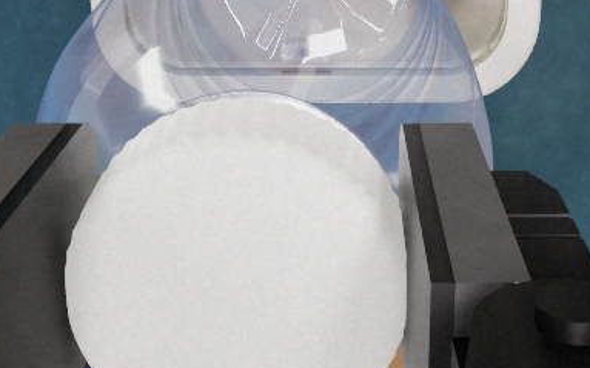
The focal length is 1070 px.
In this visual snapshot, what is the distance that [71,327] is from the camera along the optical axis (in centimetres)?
9.8

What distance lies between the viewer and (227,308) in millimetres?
96

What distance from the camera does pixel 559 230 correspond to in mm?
86

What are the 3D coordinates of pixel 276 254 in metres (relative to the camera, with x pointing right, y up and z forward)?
(-0.002, -0.006, 0.094)

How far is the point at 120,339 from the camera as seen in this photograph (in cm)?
9.7

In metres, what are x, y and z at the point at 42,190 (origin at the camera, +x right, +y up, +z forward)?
(-0.021, 0.000, 0.089)

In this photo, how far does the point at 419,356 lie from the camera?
0.080 metres

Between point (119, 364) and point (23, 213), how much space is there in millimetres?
20

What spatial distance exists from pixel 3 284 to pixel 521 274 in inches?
1.48

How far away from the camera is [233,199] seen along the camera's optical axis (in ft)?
0.302

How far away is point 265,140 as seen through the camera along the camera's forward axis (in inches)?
3.56

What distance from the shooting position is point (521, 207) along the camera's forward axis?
91 mm

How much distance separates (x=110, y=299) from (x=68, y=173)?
0.039ft

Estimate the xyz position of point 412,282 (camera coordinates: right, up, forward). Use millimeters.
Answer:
(10, -8, 88)

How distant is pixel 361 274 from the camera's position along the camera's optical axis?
9.4 cm
